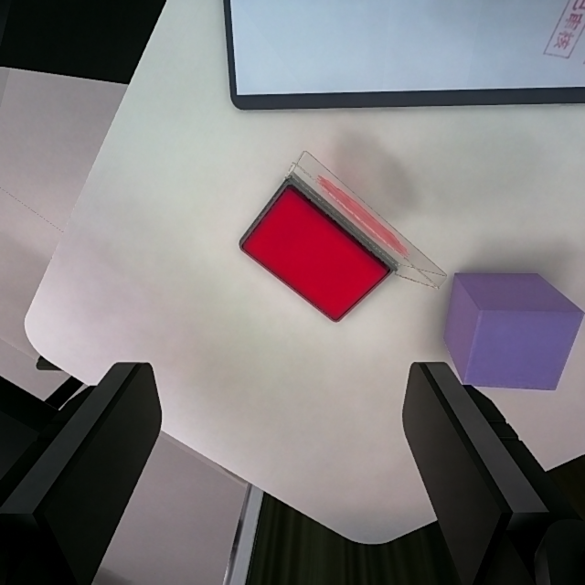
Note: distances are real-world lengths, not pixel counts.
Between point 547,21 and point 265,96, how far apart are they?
18.5cm

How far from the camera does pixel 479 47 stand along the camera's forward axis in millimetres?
223

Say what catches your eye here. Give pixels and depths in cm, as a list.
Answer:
- purple cube (522, 335): 24.5 cm
- clipboard (494, 96): 23.5 cm

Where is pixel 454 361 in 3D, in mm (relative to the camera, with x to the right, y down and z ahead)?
(139, 59, 293)

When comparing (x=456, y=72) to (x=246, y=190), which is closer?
(x=456, y=72)

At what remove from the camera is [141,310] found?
1.206ft

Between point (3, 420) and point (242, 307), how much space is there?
0.944 metres

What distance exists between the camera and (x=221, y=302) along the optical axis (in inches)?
13.70

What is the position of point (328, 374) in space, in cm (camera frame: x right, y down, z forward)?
(3.9, 8.9, 37.1)

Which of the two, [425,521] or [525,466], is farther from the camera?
[425,521]

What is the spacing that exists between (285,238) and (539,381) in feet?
0.750

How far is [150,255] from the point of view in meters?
0.335

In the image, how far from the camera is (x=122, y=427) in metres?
0.068

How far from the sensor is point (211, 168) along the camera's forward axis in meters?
0.288

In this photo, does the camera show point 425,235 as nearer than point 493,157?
No

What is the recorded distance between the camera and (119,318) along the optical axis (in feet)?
1.237

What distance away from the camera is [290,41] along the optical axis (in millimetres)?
236

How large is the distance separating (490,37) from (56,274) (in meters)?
0.429
